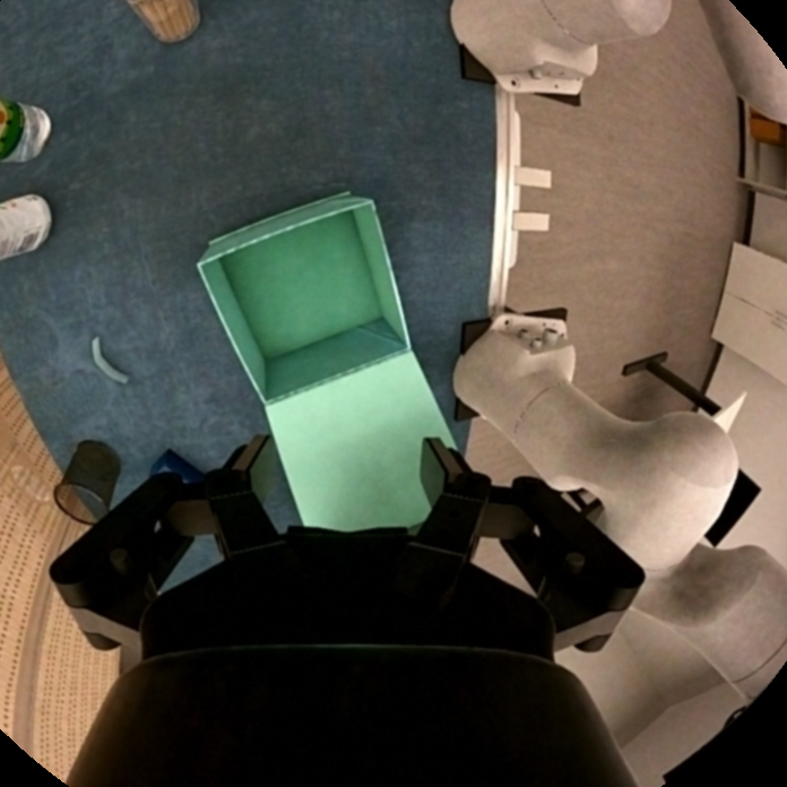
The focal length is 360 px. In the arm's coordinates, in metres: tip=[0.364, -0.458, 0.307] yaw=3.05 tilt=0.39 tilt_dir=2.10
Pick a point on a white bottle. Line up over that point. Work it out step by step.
White bottle: pixel (29, 213)
Spot straight below the gripper: (293, 284)
Error right in the image: about -0.293 m
Error up in the image: about 0.127 m
Image right, in the arm's axes = (cos(yaw), sin(yaw)) = (cos(3.05), sin(3.05)) = (-0.996, 0.091)
Image up, in the arm's axes = (-sin(yaw), cos(yaw)) = (-0.091, -0.996)
Move = error right * image right + error up * image up = -0.293 * (-0.996, 0.091) + 0.127 * (-0.091, -0.996) = (0.280, -0.153) m
New position = tip + move = (0.364, -0.458) + (0.280, -0.153) = (0.644, -0.611) m
Distance to move = sqrt(0.280^2 + (-0.153)^2) = 0.319 m
Lined up already (within 0.02 m)? 0.319 >= 0.02, so no
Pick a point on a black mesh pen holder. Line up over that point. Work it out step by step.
Black mesh pen holder: pixel (88, 475)
Spot straight below the gripper: (293, 284)
Error right in the image: about -0.307 m
Error up in the image: about -0.204 m
Image right, in the arm's axes = (cos(yaw), sin(yaw)) = (cos(3.05), sin(3.05)) = (-0.996, 0.091)
Image up, in the arm's axes = (-sin(yaw), cos(yaw)) = (-0.091, -0.996)
Move = error right * image right + error up * image up = -0.307 * (-0.996, 0.091) + (-0.204) * (-0.091, -0.996) = (0.324, 0.175) m
New position = tip + move = (0.364, -0.458) + (0.324, 0.175) = (0.688, -0.283) m
Distance to move = sqrt(0.324^2 + 0.175^2) = 0.368 m
Lined up already (within 0.02 m)? 0.368 >= 0.02, so no
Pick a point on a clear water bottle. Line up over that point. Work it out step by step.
Clear water bottle: pixel (26, 147)
Spot straight below the gripper: (293, 284)
Error right in the image: about -0.294 m
Error up in the image: about 0.200 m
Image right, in the arm's axes = (cos(yaw), sin(yaw)) = (cos(3.05), sin(3.05)) = (-0.996, 0.091)
Image up, in the arm's axes = (-sin(yaw), cos(yaw)) = (-0.091, -0.996)
Move = error right * image right + error up * image up = -0.294 * (-0.996, 0.091) + 0.200 * (-0.091, -0.996) = (0.275, -0.226) m
New position = tip + move = (0.364, -0.458) + (0.275, -0.226) = (0.639, -0.684) m
Distance to move = sqrt(0.275^2 + (-0.226)^2) = 0.356 m
Lined up already (within 0.02 m)? 0.356 >= 0.02, so no
